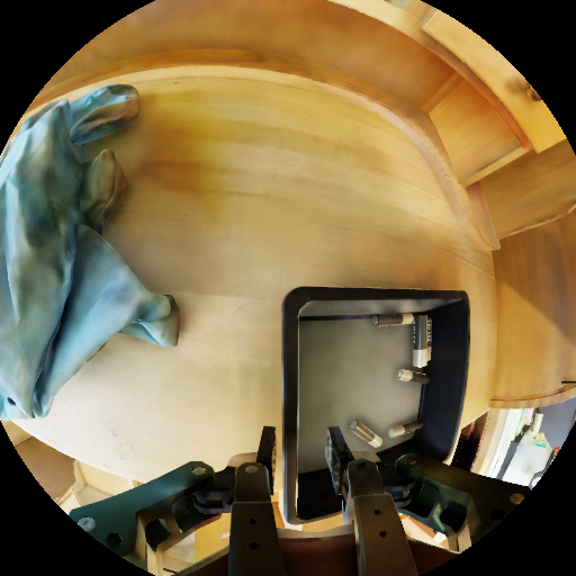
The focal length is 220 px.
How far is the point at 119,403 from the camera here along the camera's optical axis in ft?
0.388

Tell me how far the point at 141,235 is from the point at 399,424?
29.0 centimetres

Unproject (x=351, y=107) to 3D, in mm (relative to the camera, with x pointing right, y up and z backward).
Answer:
(87, 249, -219)

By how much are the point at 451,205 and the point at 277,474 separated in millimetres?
378

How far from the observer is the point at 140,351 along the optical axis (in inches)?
5.12

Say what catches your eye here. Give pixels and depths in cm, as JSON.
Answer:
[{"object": "small battery", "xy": [374, 438], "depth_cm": 15.0}, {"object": "blue cloth", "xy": [41, 291], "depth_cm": 5.6}, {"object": "large battery", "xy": [421, 350], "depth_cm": 17.0}]

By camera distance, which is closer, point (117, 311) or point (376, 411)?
point (117, 311)

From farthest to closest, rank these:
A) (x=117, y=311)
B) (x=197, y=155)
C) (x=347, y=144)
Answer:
(x=347, y=144) > (x=197, y=155) > (x=117, y=311)

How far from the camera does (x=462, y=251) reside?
22.9 cm

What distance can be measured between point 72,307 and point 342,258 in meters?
0.200

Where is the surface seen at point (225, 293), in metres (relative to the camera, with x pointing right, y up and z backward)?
(-0.045, -0.004, -0.152)

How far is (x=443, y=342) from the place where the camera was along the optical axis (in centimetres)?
16.8

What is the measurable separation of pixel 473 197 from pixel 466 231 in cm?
6.5

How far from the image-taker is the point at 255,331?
0.153 meters

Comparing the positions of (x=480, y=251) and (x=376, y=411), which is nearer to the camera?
(x=376, y=411)

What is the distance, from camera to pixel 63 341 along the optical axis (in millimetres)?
75

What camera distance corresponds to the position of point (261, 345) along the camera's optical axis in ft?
0.501

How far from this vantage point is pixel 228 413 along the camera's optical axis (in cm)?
14.0
